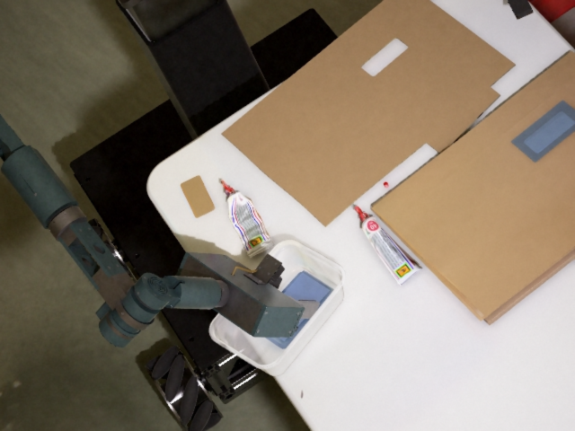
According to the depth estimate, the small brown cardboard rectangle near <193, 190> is 2.67 meters from the camera.
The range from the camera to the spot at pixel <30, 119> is 3.90 meters.
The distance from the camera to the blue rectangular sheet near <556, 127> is 2.53 meters.
